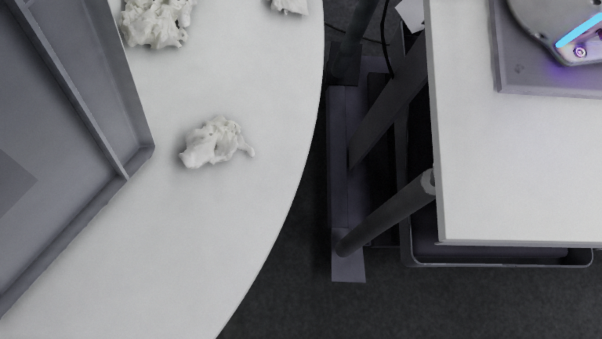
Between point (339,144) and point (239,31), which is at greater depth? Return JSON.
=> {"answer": "point (339,144)"}
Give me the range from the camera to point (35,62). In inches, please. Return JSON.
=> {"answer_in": 12.7}
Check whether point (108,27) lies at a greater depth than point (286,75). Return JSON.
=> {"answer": false}
